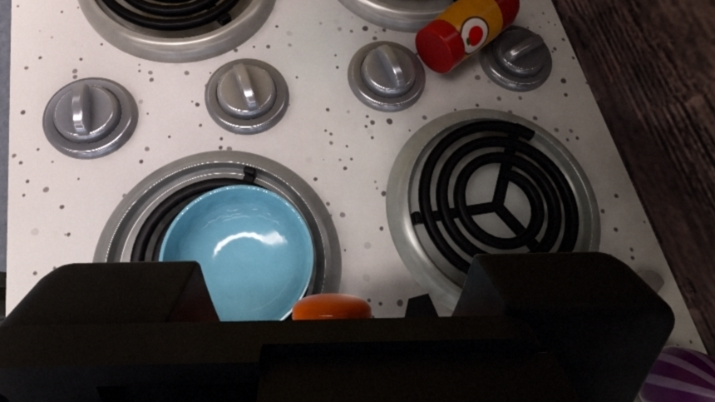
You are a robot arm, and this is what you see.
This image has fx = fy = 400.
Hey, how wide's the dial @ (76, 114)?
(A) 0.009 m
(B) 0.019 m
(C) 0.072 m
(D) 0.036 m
D
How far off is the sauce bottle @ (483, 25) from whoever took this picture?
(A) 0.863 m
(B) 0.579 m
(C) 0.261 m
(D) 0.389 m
C
